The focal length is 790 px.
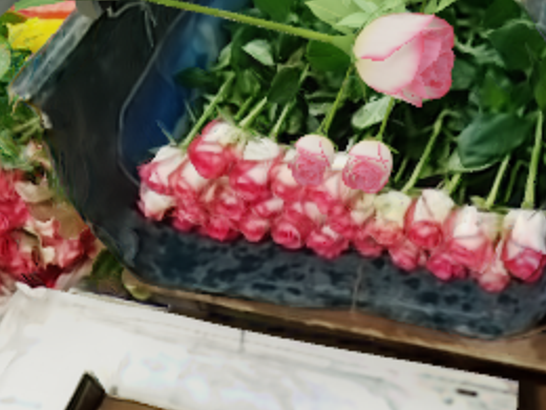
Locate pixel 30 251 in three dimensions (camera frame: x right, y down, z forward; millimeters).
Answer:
(-286, 54, 916)

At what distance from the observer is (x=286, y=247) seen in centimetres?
80.8

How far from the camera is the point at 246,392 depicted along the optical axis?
2.618ft

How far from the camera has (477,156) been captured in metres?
0.765

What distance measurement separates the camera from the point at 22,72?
0.641 meters

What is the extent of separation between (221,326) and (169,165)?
7.33 inches

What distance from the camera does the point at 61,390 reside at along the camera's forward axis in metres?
0.845

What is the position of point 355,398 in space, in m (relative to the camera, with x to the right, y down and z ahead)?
(0.077, 0.183, 0.771)

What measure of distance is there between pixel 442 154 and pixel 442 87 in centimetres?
45.5

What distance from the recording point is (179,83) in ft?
2.884

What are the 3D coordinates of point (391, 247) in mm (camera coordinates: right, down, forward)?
(109, 38, 751)

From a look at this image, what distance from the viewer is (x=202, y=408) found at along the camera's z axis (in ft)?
2.611

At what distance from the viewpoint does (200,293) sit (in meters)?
0.792

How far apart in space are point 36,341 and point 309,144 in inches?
16.05

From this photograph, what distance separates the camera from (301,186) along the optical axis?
29.22 inches
